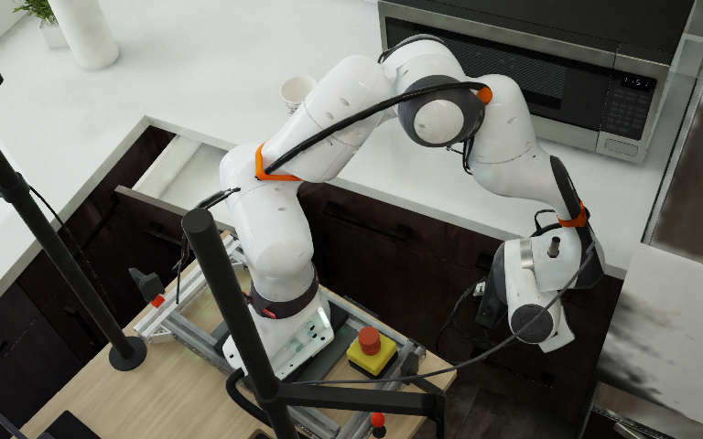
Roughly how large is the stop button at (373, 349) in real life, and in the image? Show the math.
True size ≈ 8.3 cm
Opposite edges: (358, 372), (384, 336)
Size in pixels = √((384 - 358)² + (372 - 336)²) = 44 px
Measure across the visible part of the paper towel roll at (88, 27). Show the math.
True size ≈ 11.3 cm
Opposite edges: (65, 38), (106, 19)
Size in pixels = √((106 - 65)² + (38 - 19)²) = 45 px
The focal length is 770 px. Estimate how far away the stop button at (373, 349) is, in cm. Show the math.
Distance = focal length × true size / size in pixels = 770 × 8.3 / 44 = 145.3 cm
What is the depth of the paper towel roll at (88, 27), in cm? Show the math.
Distance = focal length × true size / size in pixels = 770 × 11.3 / 45 = 193.4 cm
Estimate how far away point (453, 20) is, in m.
1.582
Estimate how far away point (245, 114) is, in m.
1.894
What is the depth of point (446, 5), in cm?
160.3
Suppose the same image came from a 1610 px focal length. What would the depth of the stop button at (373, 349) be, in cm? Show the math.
Distance = focal length × true size / size in pixels = 1610 × 8.3 / 44 = 303.7 cm
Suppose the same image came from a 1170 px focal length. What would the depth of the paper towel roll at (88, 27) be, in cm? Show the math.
Distance = focal length × true size / size in pixels = 1170 × 11.3 / 45 = 293.8 cm
